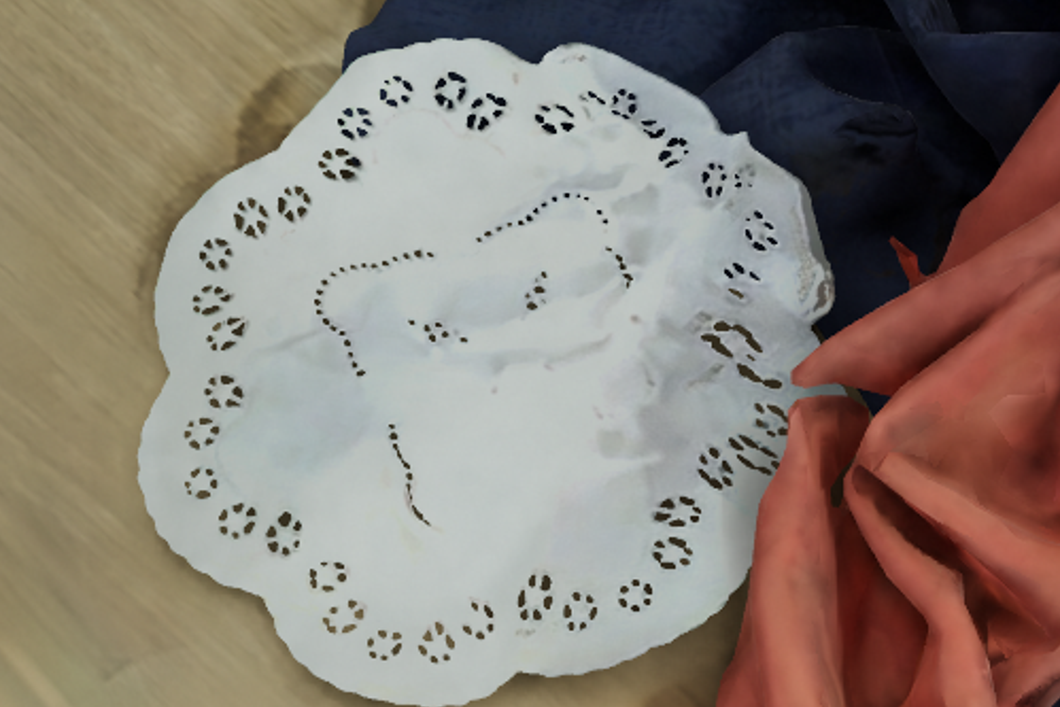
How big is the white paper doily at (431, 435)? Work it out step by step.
Actual span ≈ 21.8 cm
Opposite edges: (272, 614), (715, 118)
Span in the image = sqrt((715 - 272)^2 + (614 - 118)^2) = 665 px
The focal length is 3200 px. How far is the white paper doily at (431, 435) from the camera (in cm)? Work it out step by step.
Depth = focal length * actual span / span in the image = 3200 * 21.8 / 665 = 104.9 cm
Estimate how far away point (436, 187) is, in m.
1.066
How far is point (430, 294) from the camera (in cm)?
104.5
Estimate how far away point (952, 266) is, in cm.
100.1
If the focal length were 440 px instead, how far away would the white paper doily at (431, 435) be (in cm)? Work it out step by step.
Depth = focal length * actual span / span in the image = 440 * 21.8 / 665 = 14.4 cm
